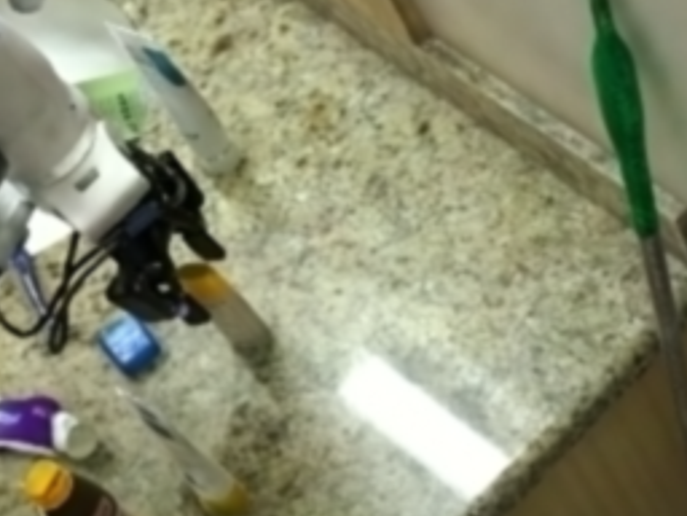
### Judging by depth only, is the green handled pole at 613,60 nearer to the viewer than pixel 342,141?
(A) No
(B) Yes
B

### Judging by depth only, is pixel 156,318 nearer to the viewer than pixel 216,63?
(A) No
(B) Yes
B

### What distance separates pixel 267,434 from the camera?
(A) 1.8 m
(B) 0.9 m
A

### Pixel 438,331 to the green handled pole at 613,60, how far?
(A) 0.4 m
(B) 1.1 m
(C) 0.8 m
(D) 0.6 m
A

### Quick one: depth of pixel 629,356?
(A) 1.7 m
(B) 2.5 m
A

